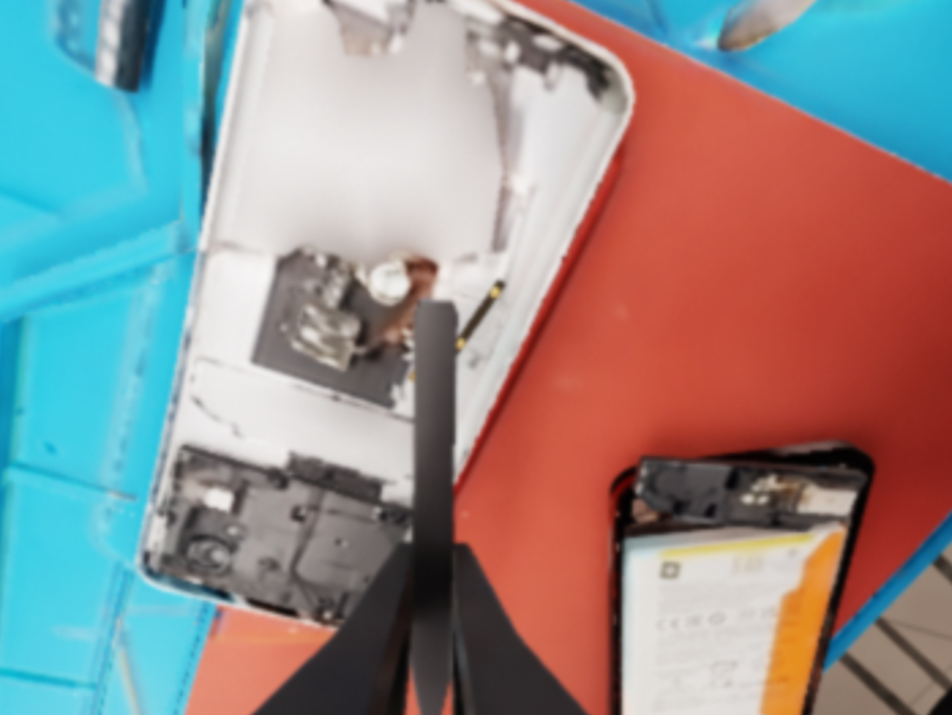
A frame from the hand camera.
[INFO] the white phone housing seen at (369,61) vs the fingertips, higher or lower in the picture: Higher
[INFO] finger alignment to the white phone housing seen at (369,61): Left: 1.2 cm / up: 9.3 cm
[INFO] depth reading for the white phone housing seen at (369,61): 10.3 cm
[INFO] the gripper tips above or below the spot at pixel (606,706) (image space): Above
